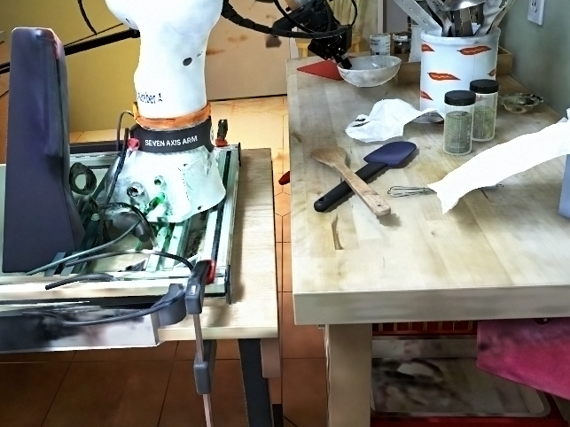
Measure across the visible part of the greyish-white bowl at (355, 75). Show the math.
Physical span: about 13.0 cm
Edge pixels: (338, 71), (398, 71)
Span in the image = 398 - 338 = 60 px
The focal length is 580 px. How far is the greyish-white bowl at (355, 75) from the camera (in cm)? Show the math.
Distance = focal length * physical span / span in the image = 580 * 13.0 / 60 = 125.7 cm
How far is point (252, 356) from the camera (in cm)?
107.2
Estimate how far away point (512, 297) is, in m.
0.69
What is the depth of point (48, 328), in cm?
76.8
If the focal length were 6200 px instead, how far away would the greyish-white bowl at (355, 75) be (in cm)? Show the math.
Distance = focal length * physical span / span in the image = 6200 * 13.0 / 60 = 1343.3 cm
